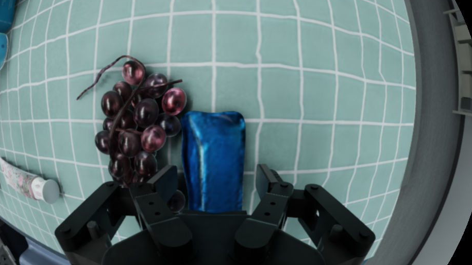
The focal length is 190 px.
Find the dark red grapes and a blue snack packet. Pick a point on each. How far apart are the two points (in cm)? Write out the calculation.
Dark red grapes: at (121, 132), depth ~ 14.3 cm
Blue snack packet: at (207, 158), depth ~ 14.9 cm
Gap across the image ~ 7.4 cm
Depth gap = 14.9 - 14.3 = 0.6 cm
Distance = sqrt(gap across the image**2 + depth gap**2) = sqrt(7.4**2 + 0.6**2) = 7.4 cm
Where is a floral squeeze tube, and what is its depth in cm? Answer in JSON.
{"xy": [18, 183], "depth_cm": 14.8}
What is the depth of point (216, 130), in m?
0.149
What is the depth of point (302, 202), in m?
0.096
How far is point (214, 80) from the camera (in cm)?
15.4
